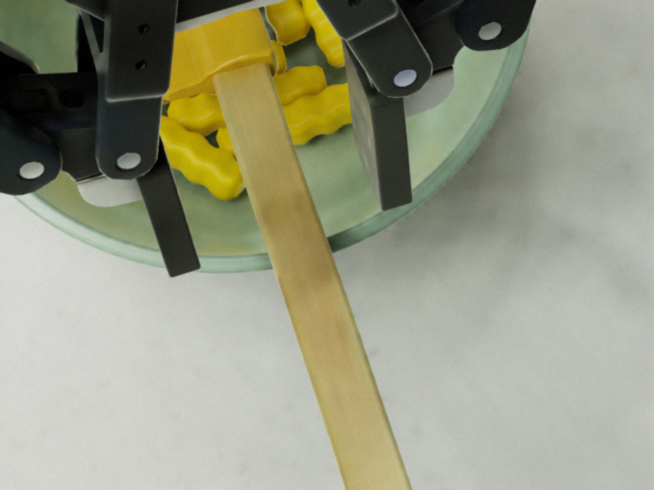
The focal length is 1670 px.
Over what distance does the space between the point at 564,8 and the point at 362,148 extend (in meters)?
0.194

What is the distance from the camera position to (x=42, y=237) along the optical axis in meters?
0.524

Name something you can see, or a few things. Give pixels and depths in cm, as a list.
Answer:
- spatula (364, 447): 37.3 cm

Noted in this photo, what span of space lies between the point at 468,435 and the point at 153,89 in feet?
0.772

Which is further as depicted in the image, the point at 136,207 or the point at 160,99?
the point at 136,207

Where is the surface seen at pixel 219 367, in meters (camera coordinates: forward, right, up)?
(0.515, -0.033, -0.038)

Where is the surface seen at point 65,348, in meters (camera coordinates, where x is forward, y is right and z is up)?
(0.517, -0.081, -0.032)

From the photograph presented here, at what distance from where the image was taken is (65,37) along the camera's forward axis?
51.6 cm

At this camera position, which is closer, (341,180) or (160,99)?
(160,99)

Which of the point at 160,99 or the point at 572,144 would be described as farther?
the point at 572,144

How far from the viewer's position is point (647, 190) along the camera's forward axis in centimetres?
52.6

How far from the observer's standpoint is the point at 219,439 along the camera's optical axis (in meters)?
0.511

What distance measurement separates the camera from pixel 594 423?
511 mm

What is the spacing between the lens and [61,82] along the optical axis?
1.075 feet

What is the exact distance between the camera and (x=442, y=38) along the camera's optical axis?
0.330 metres

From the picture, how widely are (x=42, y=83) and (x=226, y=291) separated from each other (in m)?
0.200

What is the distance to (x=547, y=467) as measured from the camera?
0.508 metres

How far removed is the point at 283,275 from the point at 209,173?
0.097 m
